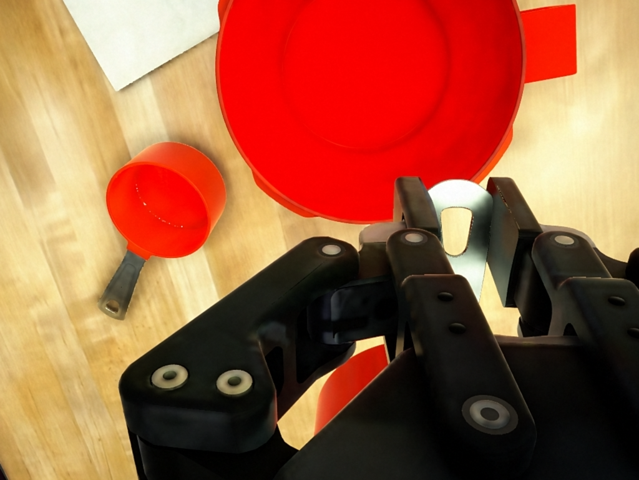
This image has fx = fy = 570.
[request] Please tell me the depth of the measuring cup located at <173, 209> as seen from the camera.
[A] 61.6 cm
[B] 35.7 cm
[reply] [B] 35.7 cm
[request] Seen from the camera, which is farther off, pixel <38, 63> or pixel <523, 470>?
[A] pixel <38, 63>
[B] pixel <523, 470>
[reply] [A] pixel <38, 63>
[request] Say which is nearer to the lens: pixel <592, 229> or pixel <306, 324>.
[A] pixel <306, 324>
[B] pixel <592, 229>
[reply] [A] pixel <306, 324>
